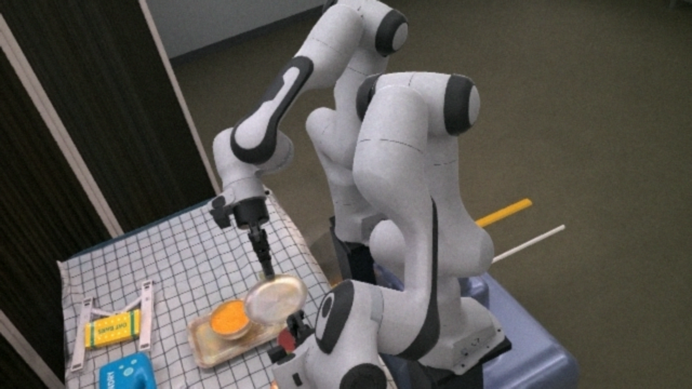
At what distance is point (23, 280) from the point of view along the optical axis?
188.6 centimetres

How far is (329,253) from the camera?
8.820 ft

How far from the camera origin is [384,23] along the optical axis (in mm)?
1334

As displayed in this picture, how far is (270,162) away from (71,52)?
3.577ft

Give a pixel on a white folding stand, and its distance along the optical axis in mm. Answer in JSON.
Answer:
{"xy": [147, 344], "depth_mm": 1581}

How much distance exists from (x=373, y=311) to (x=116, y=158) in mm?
1646

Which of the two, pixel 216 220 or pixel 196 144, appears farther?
pixel 196 144

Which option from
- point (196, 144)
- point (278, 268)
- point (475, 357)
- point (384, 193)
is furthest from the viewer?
point (196, 144)

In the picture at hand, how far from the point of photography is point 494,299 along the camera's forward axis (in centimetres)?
195.8

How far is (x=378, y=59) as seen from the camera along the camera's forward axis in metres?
1.465

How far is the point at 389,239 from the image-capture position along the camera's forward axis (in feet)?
3.905

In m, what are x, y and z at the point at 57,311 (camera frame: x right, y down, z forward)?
(-0.997, 0.406, 2.025)

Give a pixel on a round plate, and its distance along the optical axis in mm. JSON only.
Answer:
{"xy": [279, 295], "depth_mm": 1238}

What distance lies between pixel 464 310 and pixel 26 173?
1.432 meters

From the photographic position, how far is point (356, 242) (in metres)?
1.739

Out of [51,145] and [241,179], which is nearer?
[241,179]

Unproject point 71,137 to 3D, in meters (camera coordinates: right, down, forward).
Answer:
(-0.940, -0.195, 2.008)

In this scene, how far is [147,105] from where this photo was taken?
2.259 metres

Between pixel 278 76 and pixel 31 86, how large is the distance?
1044mm
